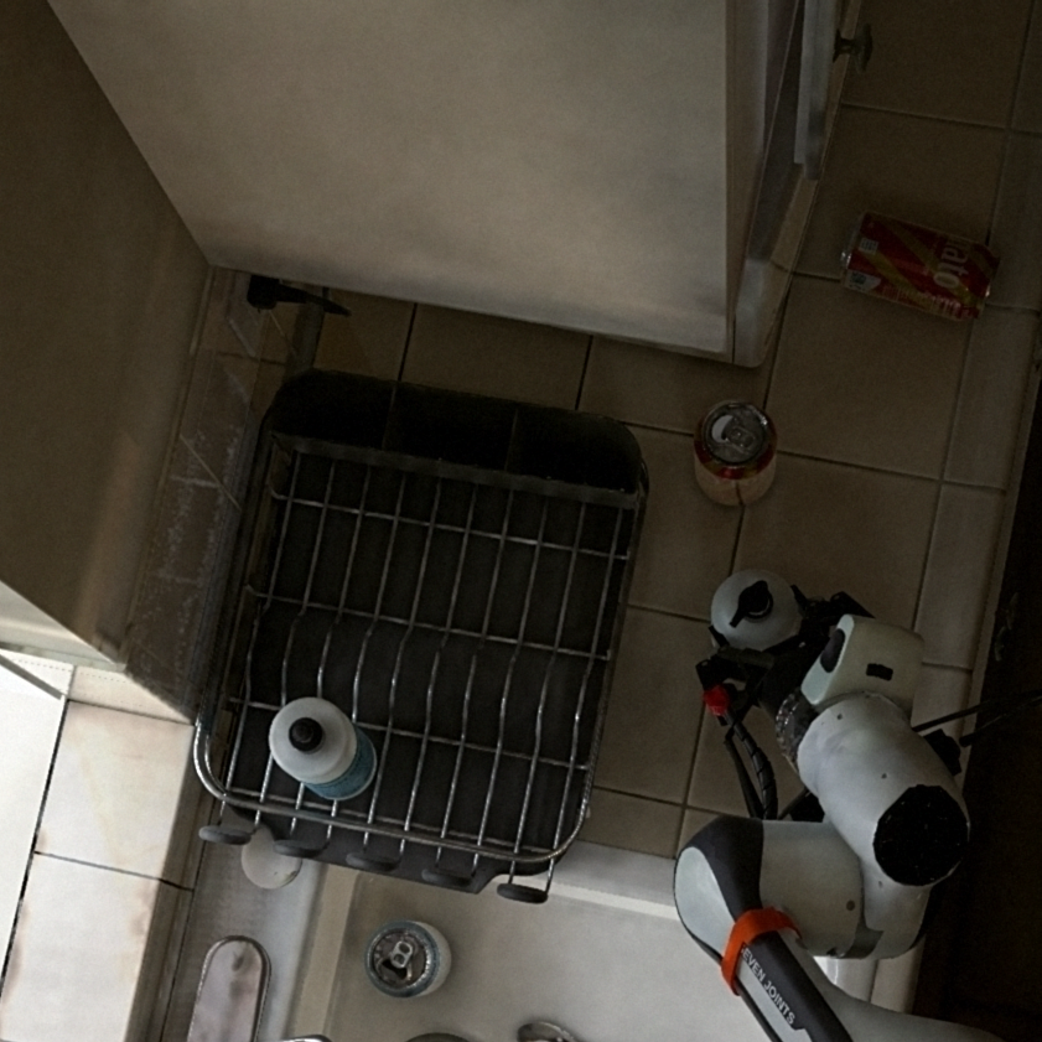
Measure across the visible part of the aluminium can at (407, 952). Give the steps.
Real span ≈ 6.5 cm
Edge pixels: (407, 920), (407, 997)
Span in pixels = 997 - 920 = 77 px
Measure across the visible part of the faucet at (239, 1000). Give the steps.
Real span ≈ 5.7 cm
Edge pixels: (197, 991), (263, 1006)
Span in pixels = √((263 - 197)² + (1006 - 991)²) = 68 px
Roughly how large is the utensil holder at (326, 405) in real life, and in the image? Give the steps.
Real span ≈ 30.3 cm
Edge pixels: (271, 402), (641, 466)
Span in pixels = √((641 - 271)² + (466 - 402)²) = 375 px
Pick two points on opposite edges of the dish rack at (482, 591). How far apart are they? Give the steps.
Real span ≈ 32.6 cm
Edge pixels: (220, 612), (611, 686)
Span in pixels = √((611 - 220)² + (686 - 612)²) = 398 px
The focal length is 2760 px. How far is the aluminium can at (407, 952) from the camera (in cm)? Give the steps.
Depth = focal length × real span / span in pixels = 2760 × 6.5 / 77 = 233.0 cm
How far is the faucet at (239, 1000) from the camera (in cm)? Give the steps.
Depth = focal length × real span / span in pixels = 2760 × 5.7 / 68 = 231.4 cm
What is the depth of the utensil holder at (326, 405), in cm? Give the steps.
Depth = focal length × real span / span in pixels = 2760 × 30.3 / 375 = 223.0 cm
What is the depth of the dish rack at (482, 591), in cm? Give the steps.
Depth = focal length × real span / span in pixels = 2760 × 32.6 / 398 = 226.1 cm
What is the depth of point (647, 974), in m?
2.44
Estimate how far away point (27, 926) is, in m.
2.25
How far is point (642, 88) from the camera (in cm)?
147.6
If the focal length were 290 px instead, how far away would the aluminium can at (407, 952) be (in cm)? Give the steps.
Depth = focal length × real span / span in pixels = 290 × 6.5 / 77 = 24.5 cm
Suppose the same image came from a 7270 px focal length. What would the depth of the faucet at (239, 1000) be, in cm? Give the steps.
Depth = focal length × real span / span in pixels = 7270 × 5.7 / 68 = 609.4 cm
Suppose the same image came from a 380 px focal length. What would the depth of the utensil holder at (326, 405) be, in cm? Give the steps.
Depth = focal length × real span / span in pixels = 380 × 30.3 / 375 = 30.7 cm
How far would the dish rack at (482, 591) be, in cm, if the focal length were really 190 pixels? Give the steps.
Depth = focal length × real span / span in pixels = 190 × 32.6 / 398 = 15.6 cm
